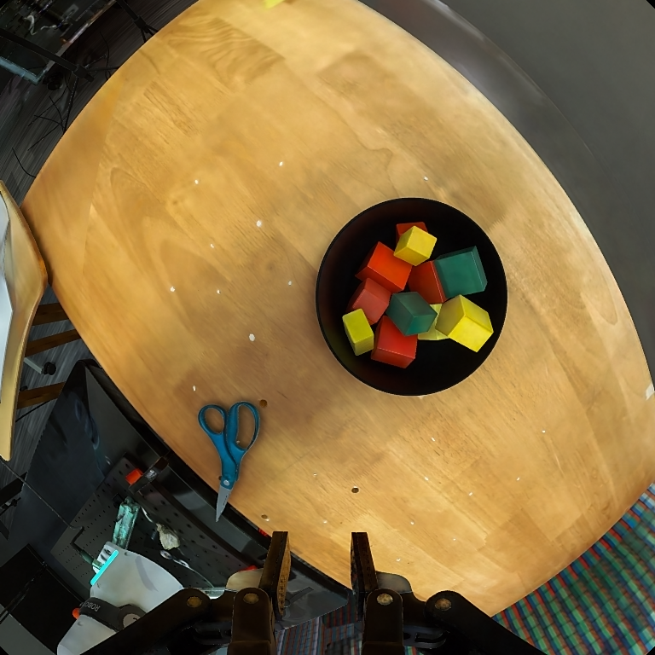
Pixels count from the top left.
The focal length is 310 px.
Q: I need to line up with the yellow block located at (360, 329). How far sideways?
[A] right 1.2 in
[B] left 1.2 in
A: [A]
Q: From the fingertips, how far forward (along the gripper axis) is the yellow block located at (360, 329)?
[A] 5.8 in
[B] 11.8 in
A: [A]
Q: How far is the green block located at (461, 275) displaced sideways from the gripper fingers?
[A] left 4.8 in
[B] right 4.8 in
A: [B]
